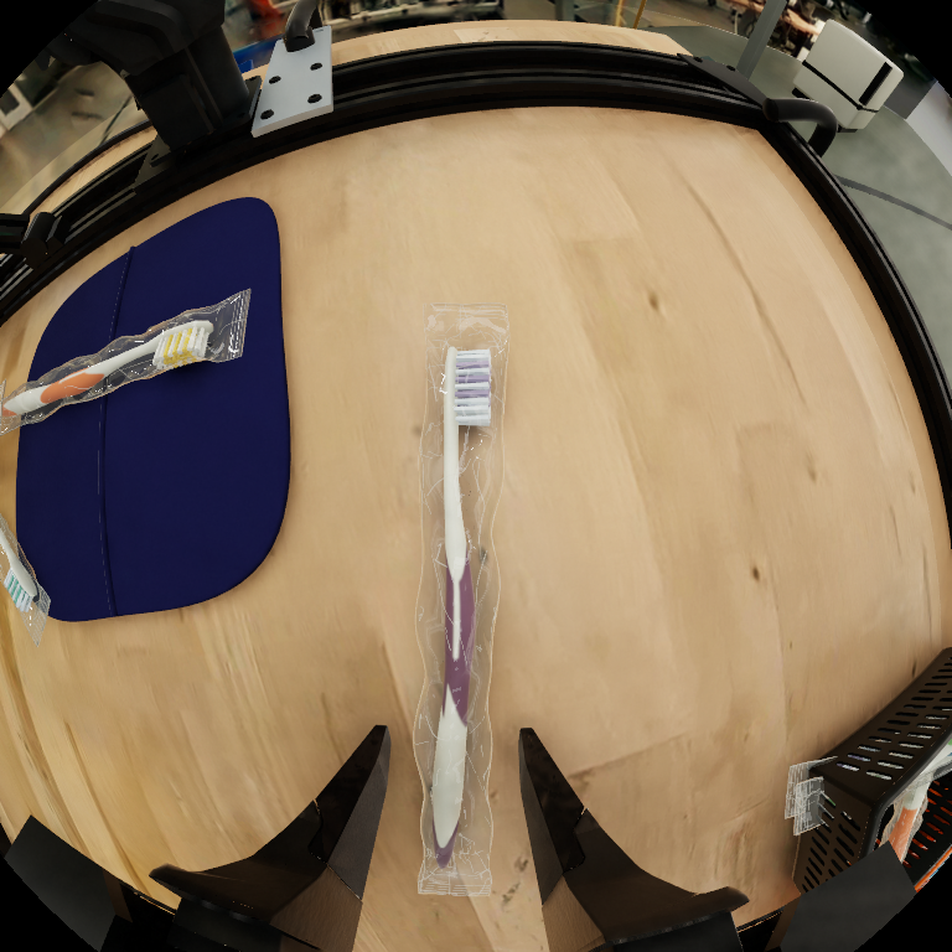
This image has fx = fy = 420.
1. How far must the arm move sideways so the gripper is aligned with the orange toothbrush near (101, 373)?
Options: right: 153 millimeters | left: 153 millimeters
left: 153 millimeters
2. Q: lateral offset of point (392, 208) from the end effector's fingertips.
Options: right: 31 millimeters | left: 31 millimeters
left: 31 millimeters
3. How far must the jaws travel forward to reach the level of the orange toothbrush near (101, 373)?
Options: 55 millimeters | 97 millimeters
55 millimeters
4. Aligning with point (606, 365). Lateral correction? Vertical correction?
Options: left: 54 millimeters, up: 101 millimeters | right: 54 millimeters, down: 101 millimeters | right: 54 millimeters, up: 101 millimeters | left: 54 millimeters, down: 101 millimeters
right: 54 millimeters, up: 101 millimeters
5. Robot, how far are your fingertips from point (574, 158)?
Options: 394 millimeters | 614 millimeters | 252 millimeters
252 millimeters
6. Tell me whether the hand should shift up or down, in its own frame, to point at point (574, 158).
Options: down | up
up
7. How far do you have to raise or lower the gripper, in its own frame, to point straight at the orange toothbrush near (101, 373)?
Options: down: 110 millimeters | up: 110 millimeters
up: 110 millimeters
